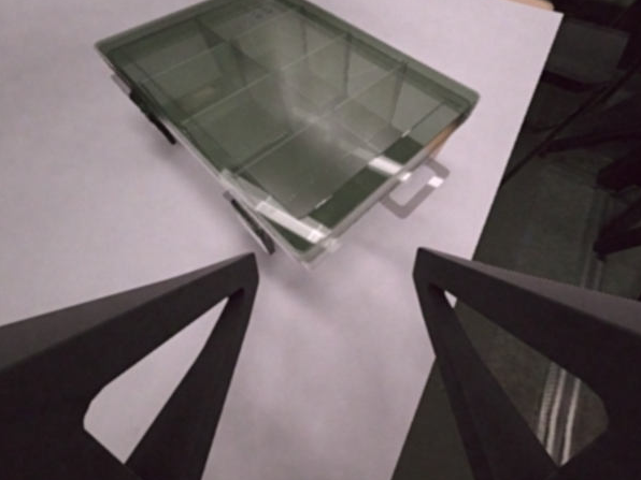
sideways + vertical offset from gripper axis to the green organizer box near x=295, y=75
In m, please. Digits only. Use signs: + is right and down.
[-0.023, -0.073]

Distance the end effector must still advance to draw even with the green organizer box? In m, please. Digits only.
0.082

